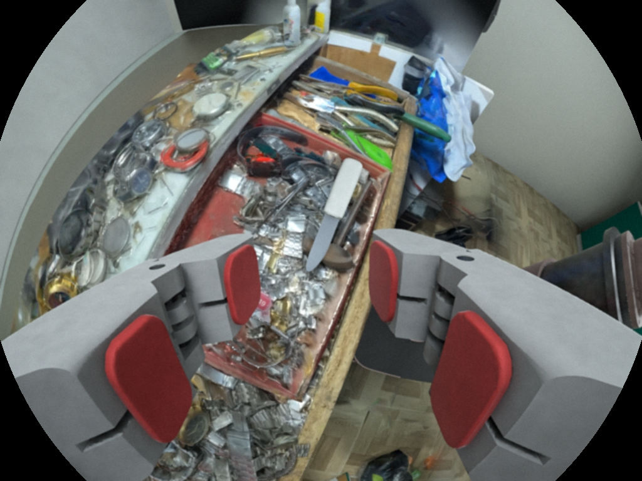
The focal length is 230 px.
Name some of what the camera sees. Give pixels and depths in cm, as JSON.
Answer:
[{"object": "blue plastic bag", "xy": [427, 108], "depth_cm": 36.3}, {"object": "white handled knife", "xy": [347, 168], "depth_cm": 26.7}]

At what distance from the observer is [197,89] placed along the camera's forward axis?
0.228 metres

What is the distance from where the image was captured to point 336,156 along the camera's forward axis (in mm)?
285

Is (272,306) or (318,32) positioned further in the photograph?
(318,32)

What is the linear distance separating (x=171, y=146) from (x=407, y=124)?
35.0cm

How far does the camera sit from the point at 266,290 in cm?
23.6

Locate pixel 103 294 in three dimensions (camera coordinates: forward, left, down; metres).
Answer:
(0.039, 0.054, 0.013)

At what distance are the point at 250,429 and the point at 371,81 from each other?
56.1 cm

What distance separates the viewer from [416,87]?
13.69 inches

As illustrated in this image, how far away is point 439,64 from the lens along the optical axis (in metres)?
0.294

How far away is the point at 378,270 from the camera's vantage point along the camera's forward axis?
94mm

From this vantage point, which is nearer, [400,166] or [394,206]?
[394,206]

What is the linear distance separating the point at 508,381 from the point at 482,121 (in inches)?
72.32

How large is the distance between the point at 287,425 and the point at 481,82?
5.735 ft

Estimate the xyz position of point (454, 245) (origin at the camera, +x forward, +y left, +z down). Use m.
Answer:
(0.079, -0.052, 0.002)

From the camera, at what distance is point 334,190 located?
0.255 meters

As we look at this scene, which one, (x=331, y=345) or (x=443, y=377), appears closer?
(x=443, y=377)

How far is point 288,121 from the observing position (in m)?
0.278
